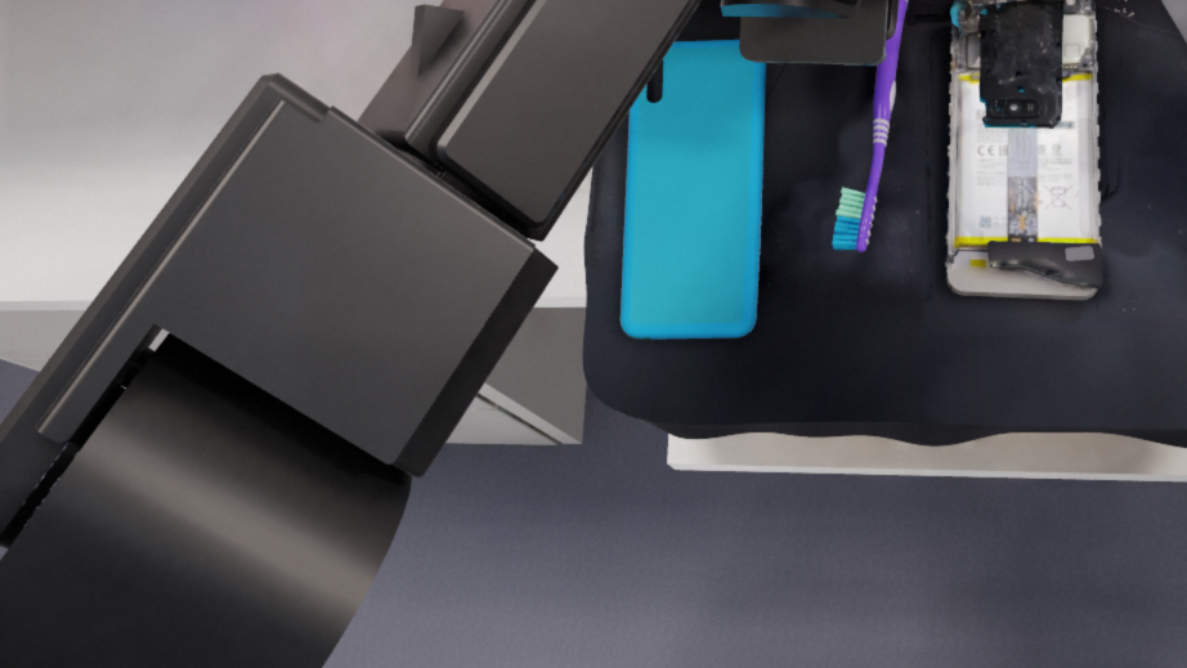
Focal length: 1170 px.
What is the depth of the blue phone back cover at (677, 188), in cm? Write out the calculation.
Actual size ≈ 7.0 cm
Edge pixels: (625, 187), (761, 192)
Size in the image = √((761 - 625)² + (192 - 187)²) = 136 px
Distance = focal length · actual size / size in the image = 1170 · 7.0 / 136 = 60.2 cm
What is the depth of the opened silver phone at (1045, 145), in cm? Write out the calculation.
Actual size ≈ 6.9 cm
Edge pixels: (950, 145), (1098, 145)
Size in the image = 1098 - 950 = 148 px
Distance = focal length · actual size / size in the image = 1170 · 6.9 / 148 = 54.5 cm
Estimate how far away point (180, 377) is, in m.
0.327
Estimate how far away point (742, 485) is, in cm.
142.8
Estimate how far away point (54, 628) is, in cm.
30.0
